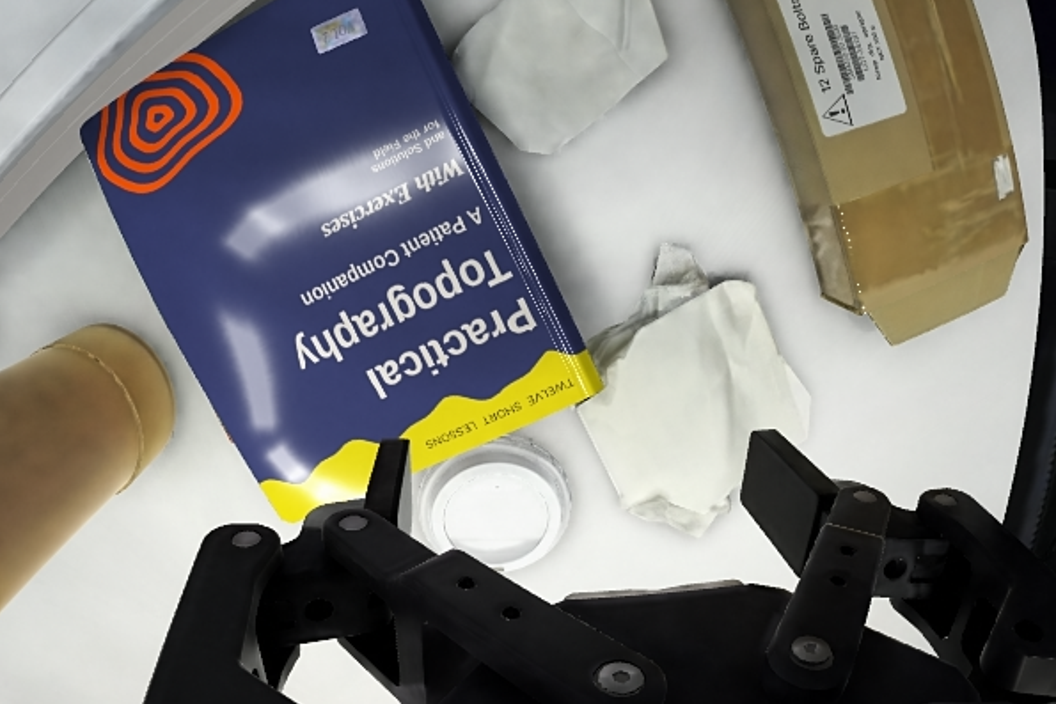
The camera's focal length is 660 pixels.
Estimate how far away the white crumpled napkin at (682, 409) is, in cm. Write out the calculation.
Real size ≈ 13.7 cm
Edges: (617, 494), (761, 306)
Size in pixels = √((761 − 617)² + (494 − 306)²) = 237 px
Distance = focal length × real size ÷ size in pixels = 660 × 13.7 ÷ 237 = 38.2 cm
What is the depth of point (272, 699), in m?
0.067
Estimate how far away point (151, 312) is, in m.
0.351
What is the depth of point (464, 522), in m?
0.364
